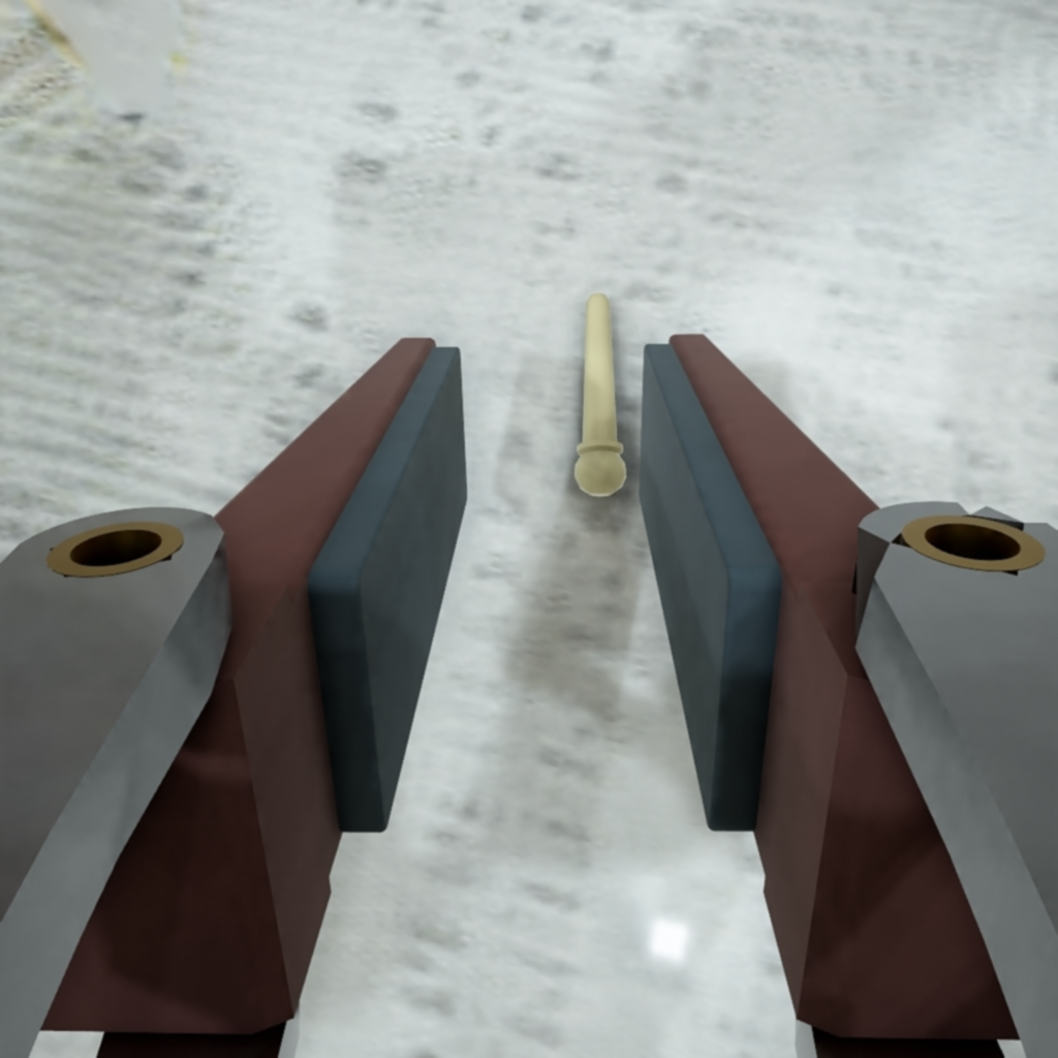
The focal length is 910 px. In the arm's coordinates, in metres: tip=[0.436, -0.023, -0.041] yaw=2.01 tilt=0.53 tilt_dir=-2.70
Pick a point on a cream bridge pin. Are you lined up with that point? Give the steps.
Cream bridge pin: at (605, 478)
Going straight down, the gripper lands at: (555, 466)
Offset right in the picture ≈ 0.007 m
Offset up in the picture ≈ -0.003 m
Picture right, in the arm's axes = (cos(yaw), sin(yaw)) = (cos(2.01), sin(2.01)) = (-0.425, 0.905)
Picture up, in the arm's axes = (-sin(yaw), cos(yaw)) = (-0.905, -0.425)
Move = offset right * picture right + offset up * picture up = 0.007 * (-0.425, 0.905) + (-0.003) * (-0.905, -0.425) = (0.000, 0.008) m
Target = tip + move = (0.436, -0.023) + (0.000, 0.008) = (0.436, -0.015) m
Distance to move = sqrt(0.000^2 + 0.008^2) = 0.008 m
Lined up (within 0.02 m)? 0.008 < 0.02, so yes
